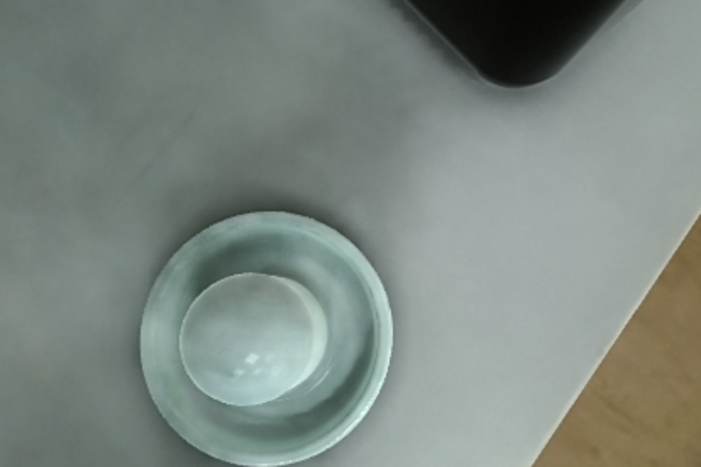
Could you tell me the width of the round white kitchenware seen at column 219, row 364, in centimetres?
9.7 centimetres
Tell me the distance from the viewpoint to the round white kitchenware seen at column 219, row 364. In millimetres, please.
121 millimetres
